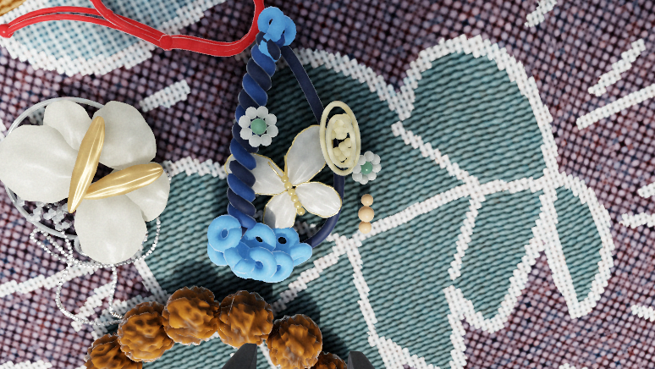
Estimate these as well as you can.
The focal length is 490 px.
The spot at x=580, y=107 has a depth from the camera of 7.0 inches.
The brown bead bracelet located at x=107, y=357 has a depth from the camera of 6.8 inches.
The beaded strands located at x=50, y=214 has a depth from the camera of 6.6 inches.
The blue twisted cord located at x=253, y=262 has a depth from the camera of 6.3 inches.
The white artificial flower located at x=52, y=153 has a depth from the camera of 6.1 inches.
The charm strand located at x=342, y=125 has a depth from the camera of 6.2 inches.
